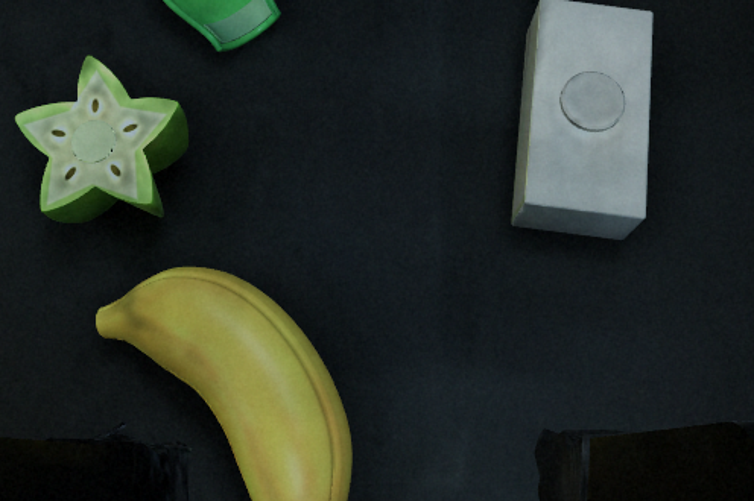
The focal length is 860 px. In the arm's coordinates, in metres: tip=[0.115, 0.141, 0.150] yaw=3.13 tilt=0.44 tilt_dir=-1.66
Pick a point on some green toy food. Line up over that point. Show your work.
Green toy food: pixel (101, 126)
Going straight down, the gripper lands at: (352, 483)
Error right in the picture ≈ -0.072 m
Error up in the picture ≈ 0.097 m
Picture right, in the arm's axes = (cos(yaw), sin(yaw)) = (cos(3.13), sin(3.13)) = (-1.000, 0.012)
Picture up, in the arm's axes = (-sin(yaw), cos(yaw)) = (-0.012, -1.000)
Move = error right × picture right + error up × picture up = -0.072 × (-1.000, 0.012) + 0.097 × (-0.012, -1.000) = (0.071, -0.098) m
Target = tip + move = (0.115, 0.141) + (0.071, -0.098) = (0.186, 0.043) m
Distance to move = √(0.071² + (-0.098)²) = 0.121 m
Lined up to begin with (within 0.02 m)? 0.121 ≥ 0.02, so no
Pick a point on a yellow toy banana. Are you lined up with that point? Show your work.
Yellow toy banana: pixel (231, 321)
Going straight down, the gripper lands at: (352, 483)
Error right in the picture ≈ -0.032 m
Error up in the picture ≈ 0.041 m
Picture right, in the arm's axes = (cos(yaw), sin(yaw)) = (cos(3.13), sin(3.13)) = (-1.000, 0.012)
Picture up, in the arm's axes = (-sin(yaw), cos(yaw)) = (-0.012, -1.000)
Move = error right × picture right + error up × picture up = -0.032 × (-1.000, 0.012) + 0.041 × (-0.012, -1.000) = (0.032, -0.041) m
Target = tip + move = (0.115, 0.141) + (0.032, -0.041) = (0.147, 0.100) m
Distance to move = √(0.032² + (-0.041)²) = 0.052 m
Lined up (within 0.02 m)? 0.052 ≥ 0.02, so no
